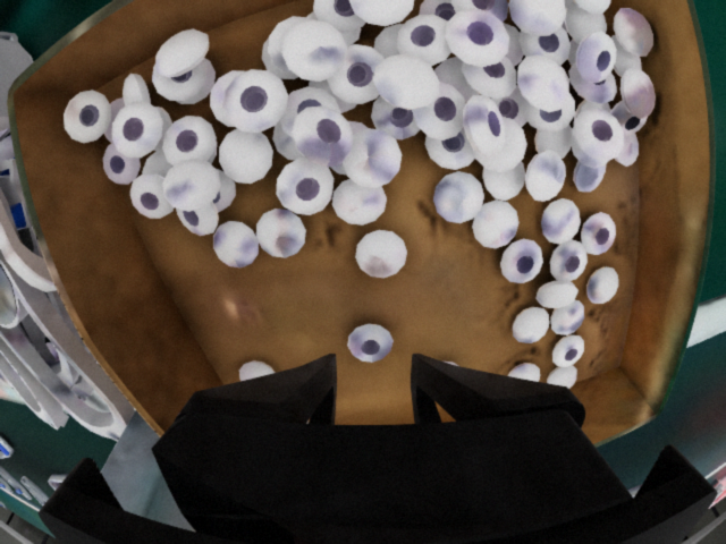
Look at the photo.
Q1. distance from camera to the white round cap at (369, 347)?
A1. The white round cap at (369, 347) sits about 145 mm away.

Q2. How far off is pixel (445, 496) from whoever took this picture?
A2. Approximately 37 mm.

Q3. Relative to the camera, is pixel (338, 75) nearer than pixel (672, 314)? True or false?
A3. true

Q4. Pixel (461, 218) to the white round cap at (369, 347), how far?
A4. Close to 67 mm.

Q5. which of pixel (653, 404) and pixel (524, 22) does the camera see from farther away
A5. Pixel (653, 404) is more distant.

